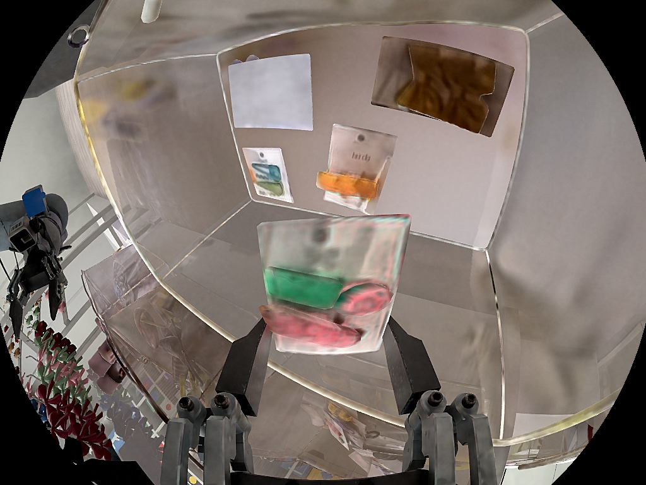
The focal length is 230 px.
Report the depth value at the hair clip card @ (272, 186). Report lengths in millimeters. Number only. 270
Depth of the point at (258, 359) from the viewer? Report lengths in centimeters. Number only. 8.7
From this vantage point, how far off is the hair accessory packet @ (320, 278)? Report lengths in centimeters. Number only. 8.6
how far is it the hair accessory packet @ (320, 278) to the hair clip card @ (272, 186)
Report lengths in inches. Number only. 8.3
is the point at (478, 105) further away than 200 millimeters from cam no
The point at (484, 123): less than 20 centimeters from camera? yes
